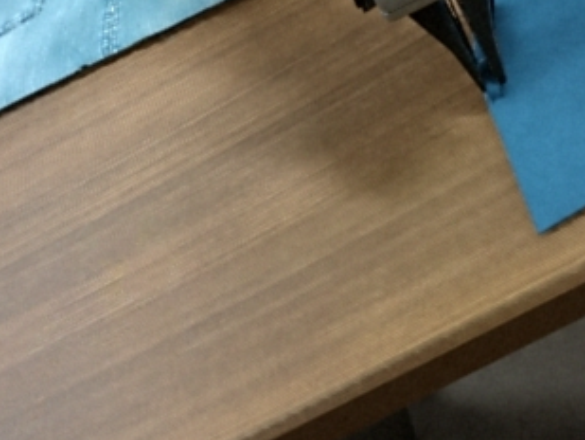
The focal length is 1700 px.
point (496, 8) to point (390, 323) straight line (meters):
0.238
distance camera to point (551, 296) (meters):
0.906
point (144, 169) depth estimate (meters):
1.137
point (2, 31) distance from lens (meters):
1.289
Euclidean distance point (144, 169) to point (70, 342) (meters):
0.139
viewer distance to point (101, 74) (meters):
1.231
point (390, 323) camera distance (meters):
0.947
